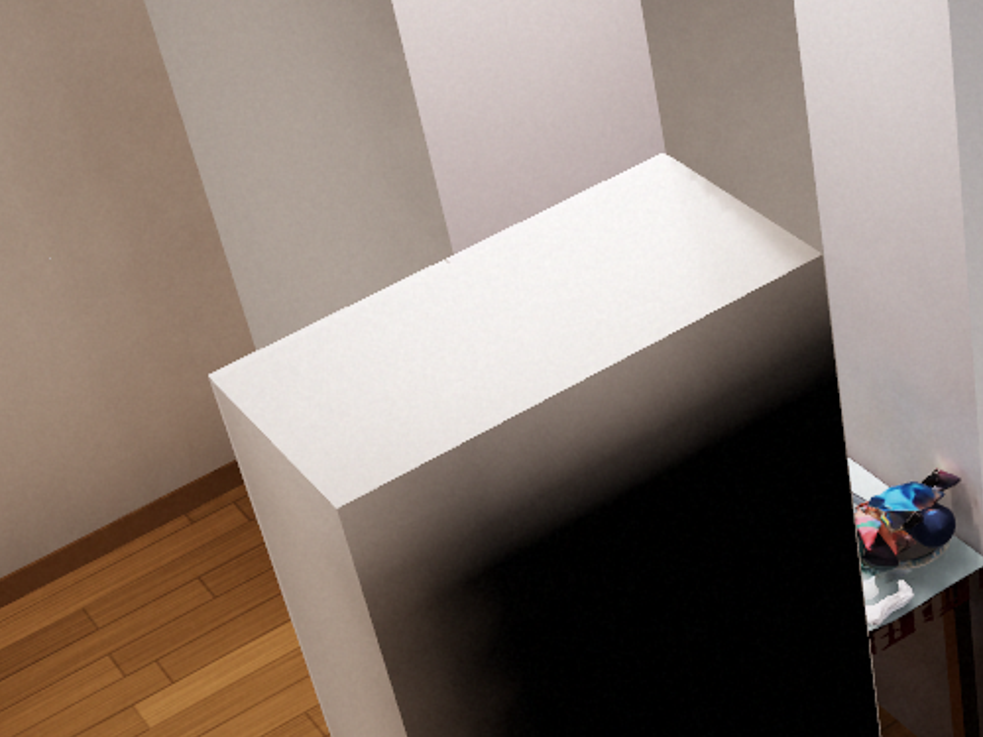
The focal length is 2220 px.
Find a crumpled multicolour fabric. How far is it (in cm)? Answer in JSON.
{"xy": [887, 508], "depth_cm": 433.7}
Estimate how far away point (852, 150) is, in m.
4.102
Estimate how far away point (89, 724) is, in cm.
552.2
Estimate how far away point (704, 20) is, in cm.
314.5
